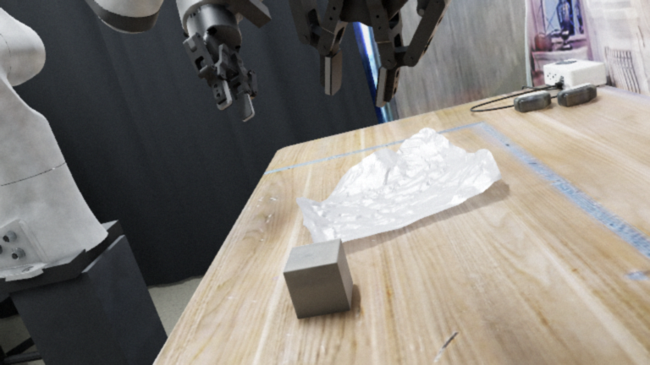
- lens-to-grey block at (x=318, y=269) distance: 18.0 in.
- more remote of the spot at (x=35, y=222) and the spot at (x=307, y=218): The spot at (x=35, y=222).
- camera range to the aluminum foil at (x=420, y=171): 29.5 in.
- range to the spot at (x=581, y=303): 15.5 in.
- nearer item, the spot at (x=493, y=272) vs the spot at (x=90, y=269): The spot at (x=493, y=272).
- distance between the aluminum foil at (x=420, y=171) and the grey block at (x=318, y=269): 13.5 in.
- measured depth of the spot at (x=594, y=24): 40.9 in.
